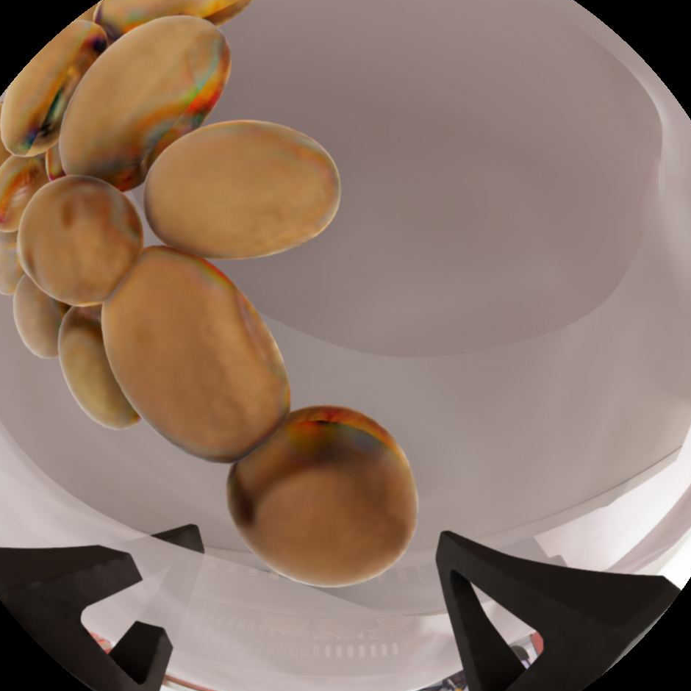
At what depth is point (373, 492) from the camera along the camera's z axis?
0.251 ft

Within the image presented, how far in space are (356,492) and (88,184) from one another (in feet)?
0.392

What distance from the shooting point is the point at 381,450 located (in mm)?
85

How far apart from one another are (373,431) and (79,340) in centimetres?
10.8

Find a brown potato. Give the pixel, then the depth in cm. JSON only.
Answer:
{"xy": [320, 515], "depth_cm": 7.1}

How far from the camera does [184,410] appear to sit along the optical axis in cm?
7.0

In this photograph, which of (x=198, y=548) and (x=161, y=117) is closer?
(x=161, y=117)

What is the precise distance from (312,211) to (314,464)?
0.225ft

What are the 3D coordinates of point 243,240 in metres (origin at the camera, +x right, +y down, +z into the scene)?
(-0.028, -0.029, 0.072)

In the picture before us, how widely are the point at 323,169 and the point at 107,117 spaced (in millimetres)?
70

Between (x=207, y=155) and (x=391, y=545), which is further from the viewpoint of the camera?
(x=391, y=545)

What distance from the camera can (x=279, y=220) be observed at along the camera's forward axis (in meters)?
0.069

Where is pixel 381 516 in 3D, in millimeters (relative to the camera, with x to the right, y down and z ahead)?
(11, 51, 75)

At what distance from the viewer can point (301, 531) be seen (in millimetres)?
71

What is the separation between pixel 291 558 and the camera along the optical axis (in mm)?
72

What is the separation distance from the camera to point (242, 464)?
0.272 ft

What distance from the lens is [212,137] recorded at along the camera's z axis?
0.056 m
